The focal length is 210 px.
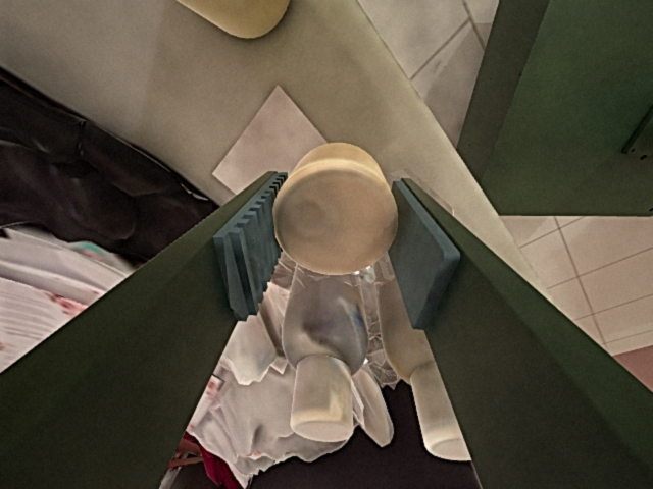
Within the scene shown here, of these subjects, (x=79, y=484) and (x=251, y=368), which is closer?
(x=79, y=484)

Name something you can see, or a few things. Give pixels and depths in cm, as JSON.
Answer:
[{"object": "grey bottle", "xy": [323, 302], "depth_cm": 12.9}]

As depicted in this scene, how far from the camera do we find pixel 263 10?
0.096 m

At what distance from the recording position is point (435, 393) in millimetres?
98

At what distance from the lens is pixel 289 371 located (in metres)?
0.191

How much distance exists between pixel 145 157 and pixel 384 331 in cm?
20.7

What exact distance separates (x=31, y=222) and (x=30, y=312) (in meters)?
0.076

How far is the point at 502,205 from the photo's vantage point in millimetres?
616

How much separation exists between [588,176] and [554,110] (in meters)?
0.223

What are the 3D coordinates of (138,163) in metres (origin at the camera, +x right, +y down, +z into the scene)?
(-0.133, -0.057, 0.150)

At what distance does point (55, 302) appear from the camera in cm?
16.1

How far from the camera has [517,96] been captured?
0.477 metres

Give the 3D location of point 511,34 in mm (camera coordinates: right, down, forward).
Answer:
(422, -480, 485)

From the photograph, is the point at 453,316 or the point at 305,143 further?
the point at 305,143

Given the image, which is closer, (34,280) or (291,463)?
(34,280)

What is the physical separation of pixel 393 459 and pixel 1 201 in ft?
1.200

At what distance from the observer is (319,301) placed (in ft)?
0.426

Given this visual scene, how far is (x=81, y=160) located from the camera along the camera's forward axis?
0.513 feet
